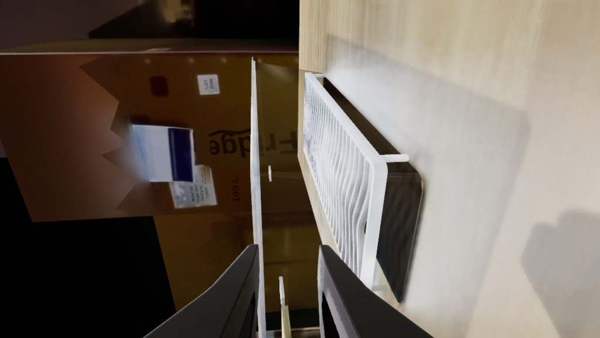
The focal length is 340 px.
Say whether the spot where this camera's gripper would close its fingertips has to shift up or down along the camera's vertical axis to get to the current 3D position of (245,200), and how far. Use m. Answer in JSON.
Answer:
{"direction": "down", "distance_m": 0.090}

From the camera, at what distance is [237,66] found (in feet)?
3.522

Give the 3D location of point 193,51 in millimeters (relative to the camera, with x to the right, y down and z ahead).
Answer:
(-333, -366, 1074)

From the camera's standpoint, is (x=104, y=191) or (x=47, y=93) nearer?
(x=47, y=93)

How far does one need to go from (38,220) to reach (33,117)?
1.268 feet

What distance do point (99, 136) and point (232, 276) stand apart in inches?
48.05

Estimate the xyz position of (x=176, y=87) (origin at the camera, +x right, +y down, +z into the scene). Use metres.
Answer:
(-0.387, -0.255, 1.078)

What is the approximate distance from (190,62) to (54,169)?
23.33 inches

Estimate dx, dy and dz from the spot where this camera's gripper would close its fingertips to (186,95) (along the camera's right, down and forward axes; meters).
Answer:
(-0.356, -0.261, 0.979)

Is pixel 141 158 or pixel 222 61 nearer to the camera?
pixel 222 61

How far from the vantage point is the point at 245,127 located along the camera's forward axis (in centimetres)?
116.2

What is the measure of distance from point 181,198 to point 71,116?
42.9 cm

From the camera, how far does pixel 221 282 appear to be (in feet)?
0.263

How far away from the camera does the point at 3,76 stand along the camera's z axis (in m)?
1.011

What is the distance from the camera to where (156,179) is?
47.64 inches

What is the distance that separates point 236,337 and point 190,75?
1097 millimetres

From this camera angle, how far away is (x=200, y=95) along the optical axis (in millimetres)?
1099

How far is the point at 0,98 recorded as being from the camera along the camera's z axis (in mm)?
1036

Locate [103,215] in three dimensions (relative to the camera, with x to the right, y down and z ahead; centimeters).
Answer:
(-71.2, 16.9, 124.9)

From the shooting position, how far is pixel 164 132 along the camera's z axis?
3.727 ft

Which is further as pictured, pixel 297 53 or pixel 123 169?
pixel 123 169

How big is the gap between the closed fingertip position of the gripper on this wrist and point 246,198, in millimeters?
1197

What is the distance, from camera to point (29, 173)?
3.759 ft

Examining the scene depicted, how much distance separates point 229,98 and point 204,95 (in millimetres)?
81

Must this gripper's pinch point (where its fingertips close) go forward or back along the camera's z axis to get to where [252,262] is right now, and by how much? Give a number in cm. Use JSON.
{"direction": "back", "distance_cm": 2.1}
